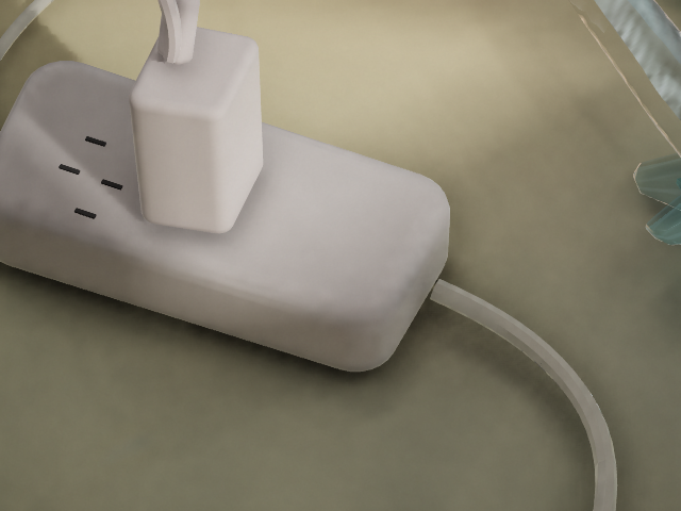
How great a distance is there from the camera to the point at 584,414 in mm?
539

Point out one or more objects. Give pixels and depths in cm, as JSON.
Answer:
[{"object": "long white charging cable", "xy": [171, 18], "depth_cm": 51.2}, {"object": "white charger plug", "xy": [212, 185], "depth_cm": 54.0}]

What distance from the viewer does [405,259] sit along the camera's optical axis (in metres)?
0.554

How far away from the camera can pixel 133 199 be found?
0.567 m

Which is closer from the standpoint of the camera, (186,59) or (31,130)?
(186,59)

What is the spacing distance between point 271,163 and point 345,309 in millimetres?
51

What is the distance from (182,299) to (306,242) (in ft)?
0.118

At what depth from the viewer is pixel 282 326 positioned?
1.823 ft

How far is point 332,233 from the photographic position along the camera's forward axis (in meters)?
0.559

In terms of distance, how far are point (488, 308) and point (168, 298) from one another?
3.25 inches

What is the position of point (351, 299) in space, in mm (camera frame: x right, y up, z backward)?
(3, -11, -546)

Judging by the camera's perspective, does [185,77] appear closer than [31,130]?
Yes

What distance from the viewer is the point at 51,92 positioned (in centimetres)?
59.1

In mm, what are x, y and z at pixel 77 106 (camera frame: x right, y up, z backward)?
(-71, 40, -588)

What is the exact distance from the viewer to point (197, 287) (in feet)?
1.828

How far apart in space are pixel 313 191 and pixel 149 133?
5.7 centimetres

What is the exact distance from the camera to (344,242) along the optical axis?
1.829 feet
